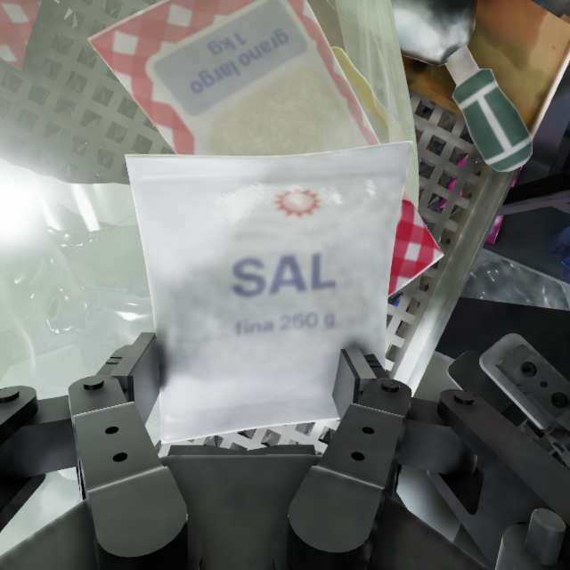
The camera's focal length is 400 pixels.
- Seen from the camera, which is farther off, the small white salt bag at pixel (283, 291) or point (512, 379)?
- Point (512, 379)
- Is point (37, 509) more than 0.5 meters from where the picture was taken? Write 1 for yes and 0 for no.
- 0
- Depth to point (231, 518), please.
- 0.067 meters
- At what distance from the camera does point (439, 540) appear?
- 0.065 meters
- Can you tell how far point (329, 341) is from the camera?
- 0.136 meters
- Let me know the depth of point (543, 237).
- 1.145 meters
